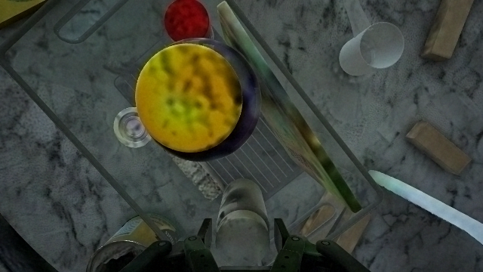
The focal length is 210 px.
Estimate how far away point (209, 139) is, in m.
0.109
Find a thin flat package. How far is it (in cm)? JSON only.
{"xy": [271, 88], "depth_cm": 11.3}
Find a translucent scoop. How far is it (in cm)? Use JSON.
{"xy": [372, 50], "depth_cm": 26.1}
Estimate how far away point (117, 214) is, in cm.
28.6
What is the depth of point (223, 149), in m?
0.131
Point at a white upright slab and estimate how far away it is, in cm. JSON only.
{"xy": [477, 228], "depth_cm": 16.8}
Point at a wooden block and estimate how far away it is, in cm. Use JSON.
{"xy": [419, 135], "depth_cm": 25.8}
